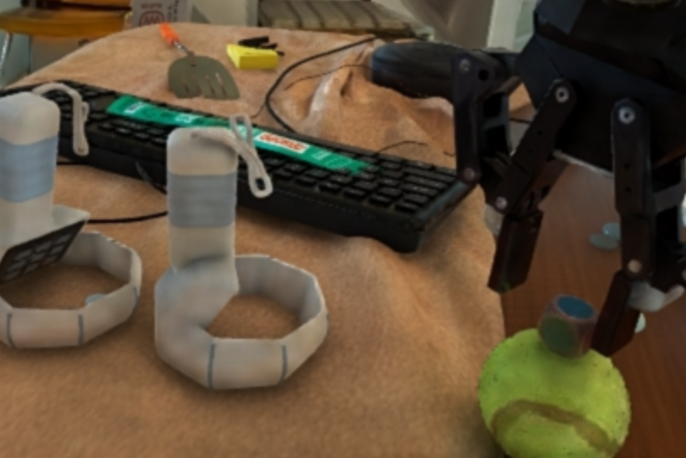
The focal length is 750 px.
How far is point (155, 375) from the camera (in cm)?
38.0
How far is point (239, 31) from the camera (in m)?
1.041
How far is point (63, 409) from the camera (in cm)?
35.9
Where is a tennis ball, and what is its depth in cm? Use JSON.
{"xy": [542, 433], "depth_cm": 31.6}
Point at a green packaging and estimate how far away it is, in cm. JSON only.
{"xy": [331, 157], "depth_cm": 57.5}
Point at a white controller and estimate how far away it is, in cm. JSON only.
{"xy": [191, 293], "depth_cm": 38.1}
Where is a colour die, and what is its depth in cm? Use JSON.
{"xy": [572, 322], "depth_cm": 31.5}
